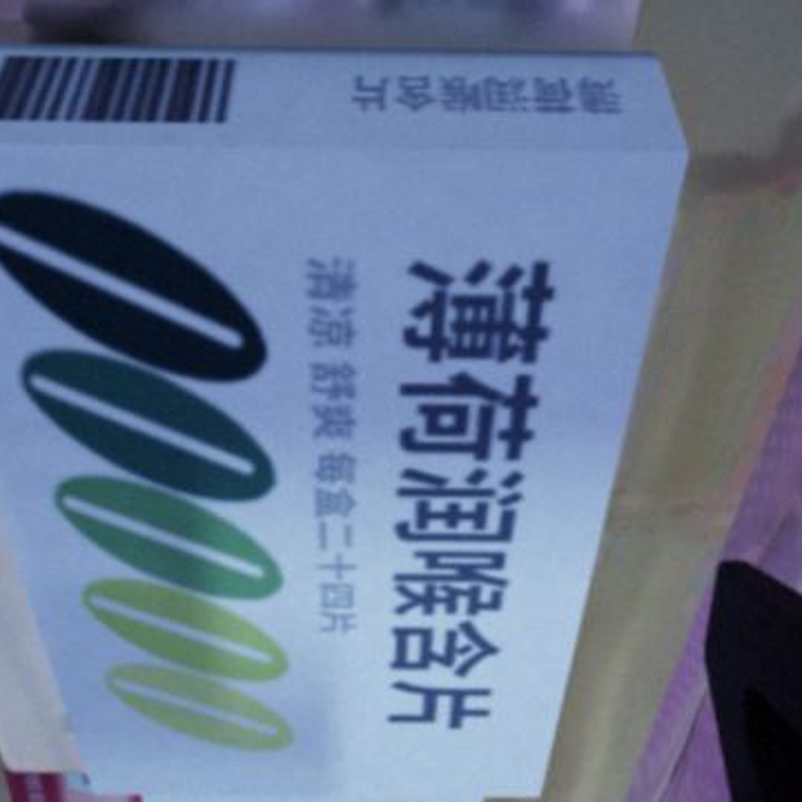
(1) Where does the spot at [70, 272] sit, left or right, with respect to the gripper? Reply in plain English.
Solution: With respect to the fingers, the spot at [70, 272] is located on the left.
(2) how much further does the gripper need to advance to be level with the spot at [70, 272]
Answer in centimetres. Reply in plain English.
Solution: Along the gripper's pointing direction, the spot at [70, 272] lies ahead of the fingertips by 0.7 centimetres.
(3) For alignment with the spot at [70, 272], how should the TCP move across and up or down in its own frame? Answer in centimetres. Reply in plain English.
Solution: The alignment correction needed for the spot at [70, 272] in the tool frame is 2.7 centimetres to the left and 4.0 centimetres up.
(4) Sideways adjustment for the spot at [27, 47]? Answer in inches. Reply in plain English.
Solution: The off-center distance of the spot at [27, 47] from the gripper centerline is 1.2 inches to the left.
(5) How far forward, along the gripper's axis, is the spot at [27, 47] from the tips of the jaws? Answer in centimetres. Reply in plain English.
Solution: To be level with the spot at [27, 47], the gripper must still advance 2.1 centimetres.
